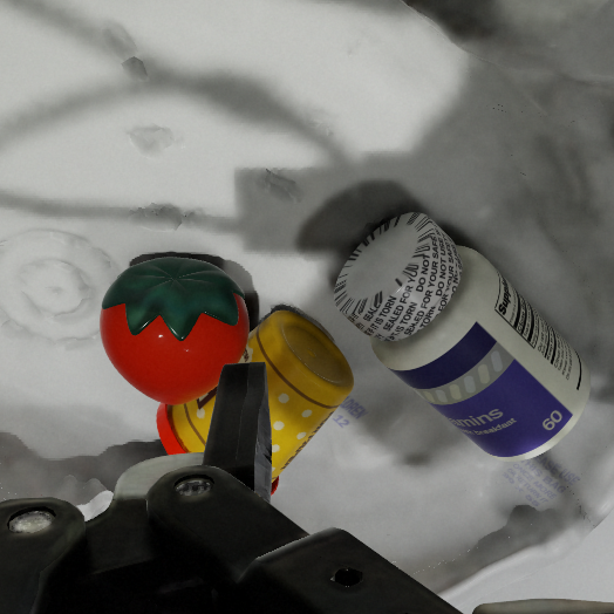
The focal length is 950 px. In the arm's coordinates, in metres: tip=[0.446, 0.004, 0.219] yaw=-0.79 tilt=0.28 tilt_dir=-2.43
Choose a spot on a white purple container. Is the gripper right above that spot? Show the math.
White purple container: at (485, 326)
Where the gripper would land: (419, 71)
Error right in the picture ≈ 0.020 m
Error up in the picture ≈ -0.064 m
Picture right, in the arm's axes = (cos(yaw), sin(yaw)) = (cos(-0.79), sin(-0.79)) = (0.704, -0.710)
Picture up, in the arm's axes = (-sin(yaw), cos(yaw)) = (0.710, 0.704)
Move = error right × picture right + error up × picture up = 0.020 × (0.704, -0.710) + (-0.064) × (0.710, 0.704) = (-0.031, -0.059) m
Target = tip + move = (0.446, 0.004) + (-0.031, -0.059) = (0.415, -0.055) m
Length of the move = √((-0.031)² + (-0.059)²) = 0.067 m
Lined up (within 0.02 m)? 0.067 ≥ 0.02, so no
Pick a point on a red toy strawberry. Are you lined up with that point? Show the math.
Red toy strawberry: at (191, 334)
Where the gripper would land: (419, 71)
Error right in the picture ≈ -0.069 m
Error up in the picture ≈ -0.063 m
Picture right, in the arm's axes = (cos(yaw), sin(yaw)) = (cos(-0.79), sin(-0.79)) = (0.704, -0.710)
Picture up, in the arm's axes = (-sin(yaw), cos(yaw)) = (0.710, 0.704)
Move = error right × picture right + error up × picture up = -0.069 × (0.704, -0.710) + (-0.063) × (0.710, 0.704) = (-0.093, 0.005) m
Target = tip + move = (0.446, 0.004) + (-0.093, 0.005) = (0.353, 0.009) m
Length of the move = √((-0.093)² + 0.005²) = 0.093 m
Lined up (within 0.02 m)? 0.093 ≥ 0.02, so no
